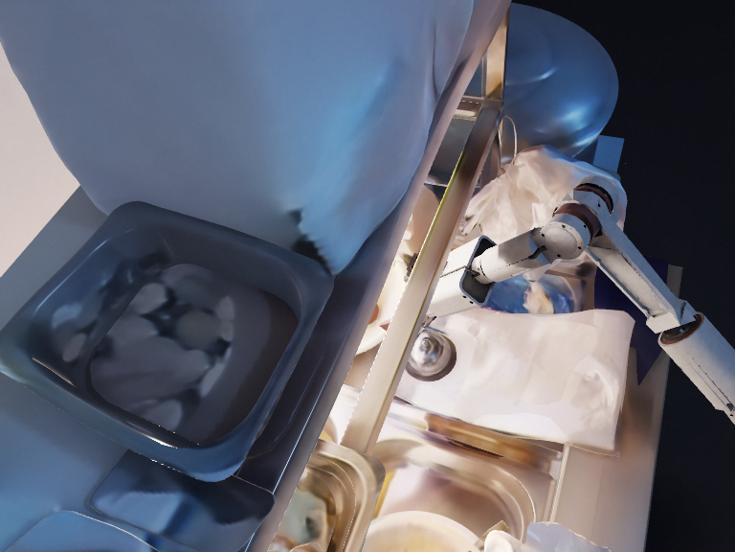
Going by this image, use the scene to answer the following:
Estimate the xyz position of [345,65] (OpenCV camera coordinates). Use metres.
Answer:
(-0.012, -0.110, 0.317)

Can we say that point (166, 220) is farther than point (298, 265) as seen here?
Yes

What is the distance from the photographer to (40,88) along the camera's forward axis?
36.1cm

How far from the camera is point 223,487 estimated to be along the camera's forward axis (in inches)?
12.31

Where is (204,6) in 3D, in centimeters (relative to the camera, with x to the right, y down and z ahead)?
(-7.5, -12.3, 27.6)

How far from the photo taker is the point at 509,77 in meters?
0.977

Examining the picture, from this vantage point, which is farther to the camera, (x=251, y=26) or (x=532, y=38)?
(x=532, y=38)

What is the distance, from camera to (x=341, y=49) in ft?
1.022

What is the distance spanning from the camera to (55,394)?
1.046ft

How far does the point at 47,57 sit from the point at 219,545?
0.926 ft

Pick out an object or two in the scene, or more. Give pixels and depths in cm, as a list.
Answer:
- white plastic bag [537, 365]: 84.4 cm
- tub [83, 294]: 37.4 cm

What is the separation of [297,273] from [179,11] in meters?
0.149

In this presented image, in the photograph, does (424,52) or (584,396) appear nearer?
(424,52)

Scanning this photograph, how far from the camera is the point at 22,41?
1.121 ft

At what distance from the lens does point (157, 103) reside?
0.327 m

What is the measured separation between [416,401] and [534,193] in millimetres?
344

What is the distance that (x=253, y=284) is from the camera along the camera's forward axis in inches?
15.29

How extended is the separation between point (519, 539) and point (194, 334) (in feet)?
1.931
